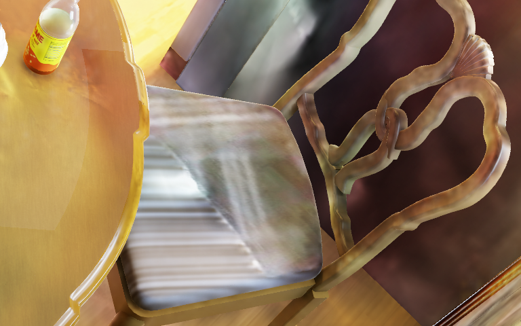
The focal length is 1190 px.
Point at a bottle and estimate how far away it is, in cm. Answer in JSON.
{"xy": [51, 43], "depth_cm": 175.4}
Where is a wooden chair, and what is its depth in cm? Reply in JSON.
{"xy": [235, 231], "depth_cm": 218.9}
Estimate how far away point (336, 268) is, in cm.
221.2
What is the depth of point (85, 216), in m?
1.728
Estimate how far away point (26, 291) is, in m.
1.629
